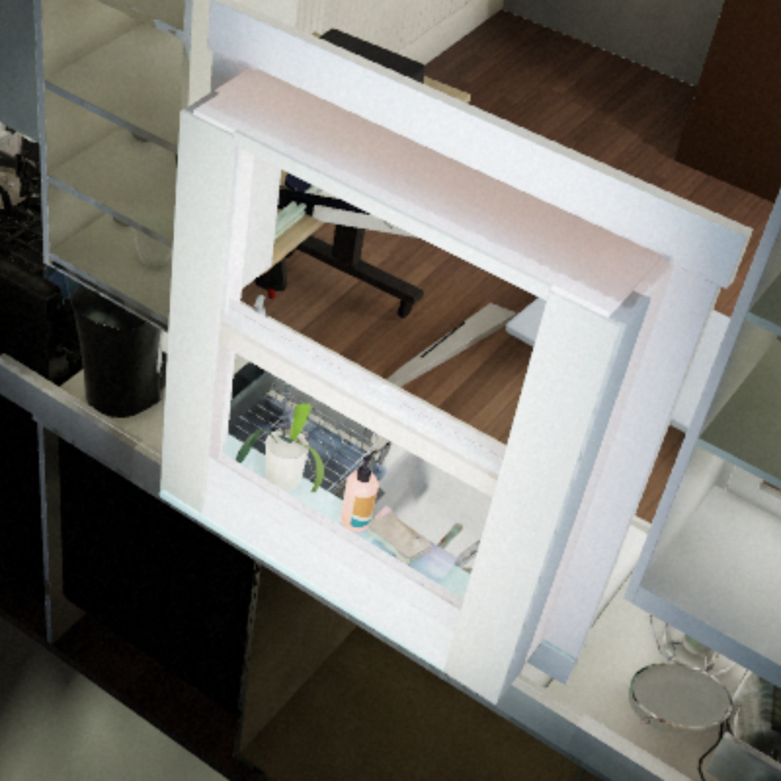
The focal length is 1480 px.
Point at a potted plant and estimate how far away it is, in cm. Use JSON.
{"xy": [286, 455], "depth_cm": 295.7}
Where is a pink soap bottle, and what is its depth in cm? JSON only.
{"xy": [366, 489], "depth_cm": 286.7}
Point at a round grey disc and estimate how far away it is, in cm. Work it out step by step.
Position in the image: (703, 699)
Endpoints: (634, 674), (721, 722)
Span in pixels = sqrt((721 - 634)^2 + (722 - 674)^2) = 99 px
Actual span ≈ 19.0 cm
Depth = focal length * actual span / span in pixels = 1480 * 19.0 / 99 = 284.0 cm
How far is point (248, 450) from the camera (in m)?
3.041
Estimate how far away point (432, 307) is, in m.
5.290
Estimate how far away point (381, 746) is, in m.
3.827
